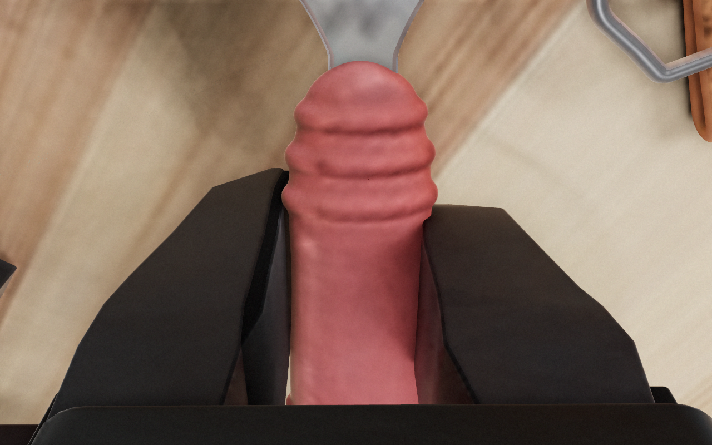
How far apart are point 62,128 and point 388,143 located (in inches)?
2.85

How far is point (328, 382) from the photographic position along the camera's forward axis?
0.296 ft

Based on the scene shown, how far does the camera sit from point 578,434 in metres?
0.022

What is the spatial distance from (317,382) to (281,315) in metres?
0.018

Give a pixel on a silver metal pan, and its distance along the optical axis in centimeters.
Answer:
(648, 63), 9.7 centimeters

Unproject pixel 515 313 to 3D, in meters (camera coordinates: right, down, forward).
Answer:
(0.016, 0.009, 0.060)

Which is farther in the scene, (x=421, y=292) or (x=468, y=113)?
(x=468, y=113)

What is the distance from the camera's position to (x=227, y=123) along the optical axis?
11.7cm

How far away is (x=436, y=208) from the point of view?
0.086m

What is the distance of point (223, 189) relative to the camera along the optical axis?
0.083m

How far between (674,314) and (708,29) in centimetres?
7.0

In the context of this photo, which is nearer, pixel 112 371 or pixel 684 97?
pixel 112 371

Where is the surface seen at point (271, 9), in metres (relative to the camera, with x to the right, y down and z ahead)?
(-0.015, -0.037, 0.106)

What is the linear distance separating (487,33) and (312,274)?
0.057m

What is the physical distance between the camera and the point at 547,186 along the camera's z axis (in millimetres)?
125

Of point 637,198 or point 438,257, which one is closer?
point 438,257

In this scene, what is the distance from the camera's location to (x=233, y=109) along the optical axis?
11.5 cm

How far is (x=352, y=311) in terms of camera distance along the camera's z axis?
83mm
